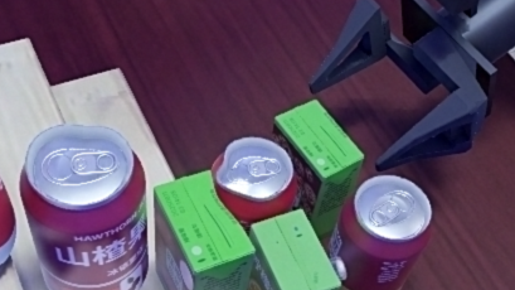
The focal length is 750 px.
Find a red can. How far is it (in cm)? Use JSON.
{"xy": [100, 168], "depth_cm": 38.3}
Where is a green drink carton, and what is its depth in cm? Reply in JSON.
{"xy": [185, 247], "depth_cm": 43.8}
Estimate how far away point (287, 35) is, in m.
0.763
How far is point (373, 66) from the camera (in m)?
0.751
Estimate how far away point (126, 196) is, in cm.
38.3
